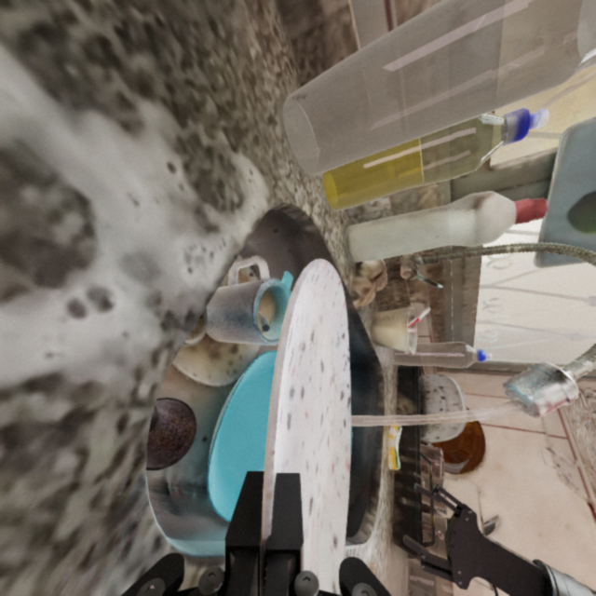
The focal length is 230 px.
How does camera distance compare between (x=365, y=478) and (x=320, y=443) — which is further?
(x=365, y=478)

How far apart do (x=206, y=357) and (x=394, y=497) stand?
0.60 m

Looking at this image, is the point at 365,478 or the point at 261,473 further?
the point at 365,478

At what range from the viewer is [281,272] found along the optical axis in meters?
0.39

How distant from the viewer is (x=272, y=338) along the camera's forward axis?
0.29 meters

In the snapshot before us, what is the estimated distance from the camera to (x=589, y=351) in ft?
0.81

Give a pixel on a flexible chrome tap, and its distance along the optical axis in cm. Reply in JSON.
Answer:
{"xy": [550, 394], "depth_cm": 22.9}

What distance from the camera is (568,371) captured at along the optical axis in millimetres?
241

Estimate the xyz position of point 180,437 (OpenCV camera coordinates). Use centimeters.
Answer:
(-11.6, 13.7, 23.1)

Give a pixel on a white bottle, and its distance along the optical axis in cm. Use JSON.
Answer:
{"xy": [480, 226], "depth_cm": 30.2}

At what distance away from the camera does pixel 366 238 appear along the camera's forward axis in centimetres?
37.6

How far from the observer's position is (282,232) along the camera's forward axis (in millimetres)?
323

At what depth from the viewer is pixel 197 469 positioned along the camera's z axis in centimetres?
29.4

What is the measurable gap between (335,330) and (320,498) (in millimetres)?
108

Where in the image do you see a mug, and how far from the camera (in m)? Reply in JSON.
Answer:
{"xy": [235, 327], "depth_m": 0.274}

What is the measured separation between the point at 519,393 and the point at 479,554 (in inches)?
9.88

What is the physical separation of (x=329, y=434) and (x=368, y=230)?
12.04 inches

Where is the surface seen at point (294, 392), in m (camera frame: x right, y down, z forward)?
(-0.001, 0.040, 0.100)

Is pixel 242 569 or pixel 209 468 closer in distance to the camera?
pixel 242 569

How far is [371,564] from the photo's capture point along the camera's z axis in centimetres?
37.8
